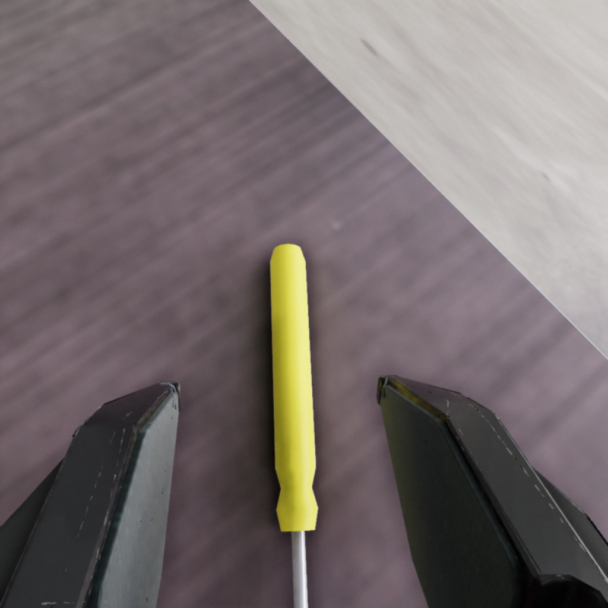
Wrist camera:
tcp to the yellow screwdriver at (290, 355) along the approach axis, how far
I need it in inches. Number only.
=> 0.6
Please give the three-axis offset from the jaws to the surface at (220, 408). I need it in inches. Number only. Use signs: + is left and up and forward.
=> [+0.5, -0.5, +0.5]
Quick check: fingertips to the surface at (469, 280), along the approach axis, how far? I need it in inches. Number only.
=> 1.4
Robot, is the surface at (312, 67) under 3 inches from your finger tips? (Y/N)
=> N.
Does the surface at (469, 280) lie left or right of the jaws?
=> right
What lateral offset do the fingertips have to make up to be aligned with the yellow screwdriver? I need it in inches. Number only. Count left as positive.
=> -0.1
